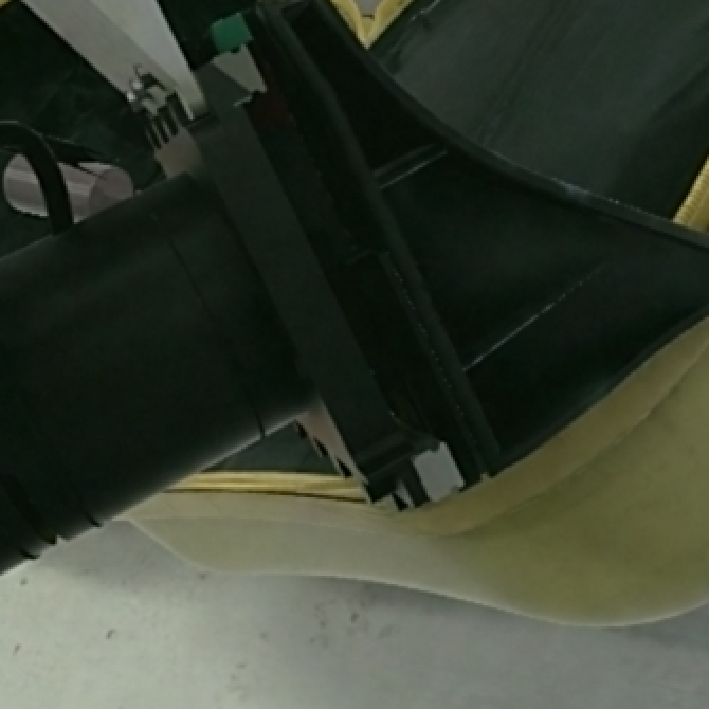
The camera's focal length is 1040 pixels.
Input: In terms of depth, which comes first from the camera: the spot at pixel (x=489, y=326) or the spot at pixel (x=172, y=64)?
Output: the spot at pixel (x=172, y=64)
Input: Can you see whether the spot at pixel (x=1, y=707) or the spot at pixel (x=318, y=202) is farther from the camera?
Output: the spot at pixel (x=1, y=707)
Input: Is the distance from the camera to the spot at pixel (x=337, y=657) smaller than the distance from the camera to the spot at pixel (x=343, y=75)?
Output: no
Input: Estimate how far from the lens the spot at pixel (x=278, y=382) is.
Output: approx. 7.8 inches
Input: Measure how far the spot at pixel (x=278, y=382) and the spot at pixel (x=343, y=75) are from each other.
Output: approx. 2.4 inches
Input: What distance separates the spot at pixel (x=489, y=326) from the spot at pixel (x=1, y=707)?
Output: approx. 20.4 inches
